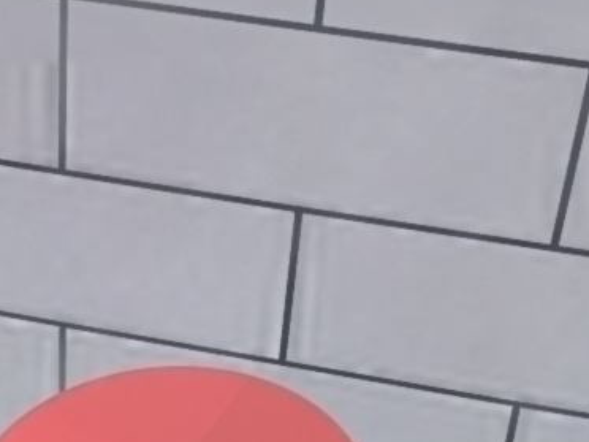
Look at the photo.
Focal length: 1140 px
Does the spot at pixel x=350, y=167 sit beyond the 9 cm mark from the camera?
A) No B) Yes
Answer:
B
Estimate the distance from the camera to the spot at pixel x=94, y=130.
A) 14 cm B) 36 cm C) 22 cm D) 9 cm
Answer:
C
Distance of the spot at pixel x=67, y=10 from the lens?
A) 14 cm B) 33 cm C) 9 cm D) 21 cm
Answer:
D
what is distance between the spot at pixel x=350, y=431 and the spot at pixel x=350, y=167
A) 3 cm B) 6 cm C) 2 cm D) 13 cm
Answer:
B
